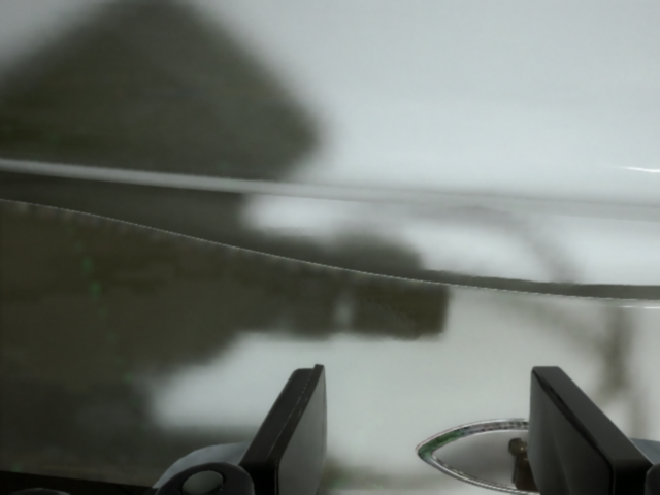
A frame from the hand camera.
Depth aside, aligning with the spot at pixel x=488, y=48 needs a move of 2 cm right and 9 cm up.
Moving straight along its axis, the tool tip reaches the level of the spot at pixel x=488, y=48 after 5 cm.
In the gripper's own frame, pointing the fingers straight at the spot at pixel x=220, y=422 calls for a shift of 8 cm left and 5 cm down.
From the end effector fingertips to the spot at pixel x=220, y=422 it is 12 cm.
